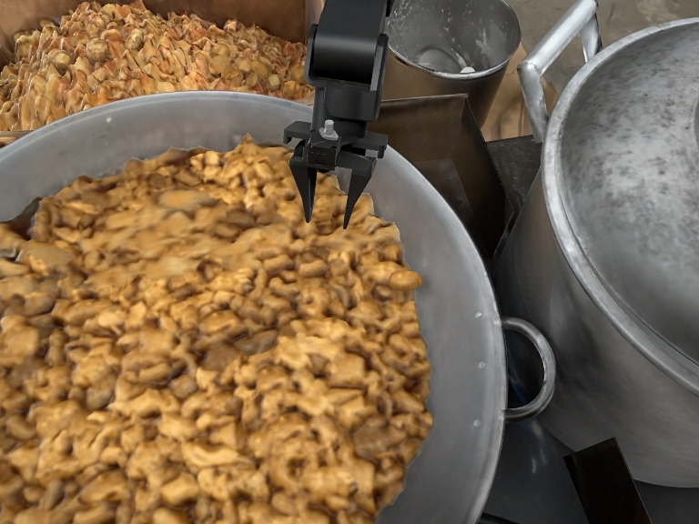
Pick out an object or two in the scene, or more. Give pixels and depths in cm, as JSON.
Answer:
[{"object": "fried snack", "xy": [319, 210], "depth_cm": 63.9}]

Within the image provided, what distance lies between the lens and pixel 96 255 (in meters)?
0.617

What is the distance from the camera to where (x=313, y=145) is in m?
0.476

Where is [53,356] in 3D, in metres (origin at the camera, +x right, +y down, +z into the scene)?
(-0.298, 0.095, 0.559)

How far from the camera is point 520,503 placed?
625 mm

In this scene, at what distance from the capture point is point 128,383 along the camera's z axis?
0.550 meters

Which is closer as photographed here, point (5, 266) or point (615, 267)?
point (615, 267)

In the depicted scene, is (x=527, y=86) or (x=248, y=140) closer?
(x=527, y=86)

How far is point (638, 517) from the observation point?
514 mm

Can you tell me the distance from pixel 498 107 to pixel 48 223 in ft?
3.452

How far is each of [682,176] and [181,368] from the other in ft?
1.567

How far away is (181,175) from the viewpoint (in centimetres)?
67.2

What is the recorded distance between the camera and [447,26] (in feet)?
4.242

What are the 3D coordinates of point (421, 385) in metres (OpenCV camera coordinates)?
(0.074, 0.126, 0.567)

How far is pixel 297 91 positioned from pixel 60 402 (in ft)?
1.804

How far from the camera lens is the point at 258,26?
3.051 ft

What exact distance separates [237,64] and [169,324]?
45.7 cm
